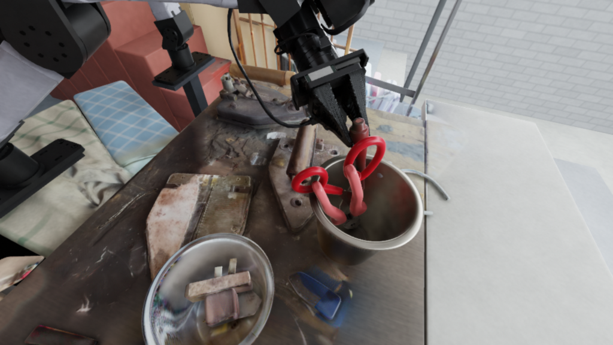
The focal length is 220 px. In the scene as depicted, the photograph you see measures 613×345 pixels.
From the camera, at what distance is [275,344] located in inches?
11.96

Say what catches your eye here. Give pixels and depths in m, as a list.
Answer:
- brown block (215, 297): 0.260 m
- pink handled pliers (354, 179): 0.240 m
- gray cord (405, 171): 0.498 m

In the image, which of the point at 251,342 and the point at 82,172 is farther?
the point at 82,172

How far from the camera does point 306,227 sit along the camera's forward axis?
413 mm

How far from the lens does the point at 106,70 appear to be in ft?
4.642

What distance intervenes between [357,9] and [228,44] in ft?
5.161

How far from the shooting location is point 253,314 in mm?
285

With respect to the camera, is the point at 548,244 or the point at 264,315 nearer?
the point at 264,315

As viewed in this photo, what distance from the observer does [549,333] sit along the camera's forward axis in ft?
1.081

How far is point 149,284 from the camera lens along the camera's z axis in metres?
0.341

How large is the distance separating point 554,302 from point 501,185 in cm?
23.2

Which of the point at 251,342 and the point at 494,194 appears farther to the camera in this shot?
the point at 494,194

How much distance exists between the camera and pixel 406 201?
0.302 m

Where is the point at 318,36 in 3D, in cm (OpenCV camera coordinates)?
(1.6, -17.4, 28.6)

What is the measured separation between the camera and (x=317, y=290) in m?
0.338

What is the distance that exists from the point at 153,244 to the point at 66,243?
0.156 m

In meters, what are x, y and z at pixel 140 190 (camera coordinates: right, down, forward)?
(-0.329, 0.035, 0.444)

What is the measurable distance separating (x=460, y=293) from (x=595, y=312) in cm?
20.7
